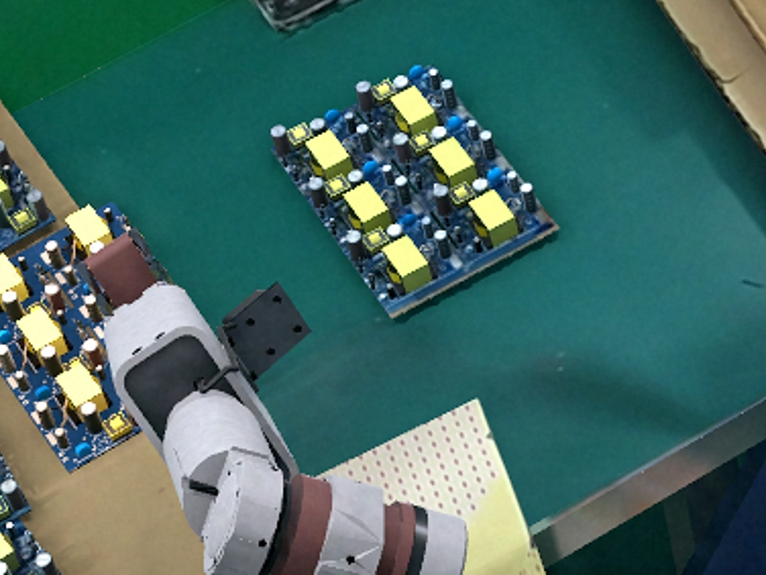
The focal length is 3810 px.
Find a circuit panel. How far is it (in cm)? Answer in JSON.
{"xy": [394, 272], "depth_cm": 187.5}
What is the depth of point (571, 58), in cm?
197.5
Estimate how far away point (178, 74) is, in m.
1.994
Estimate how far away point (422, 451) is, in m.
1.824
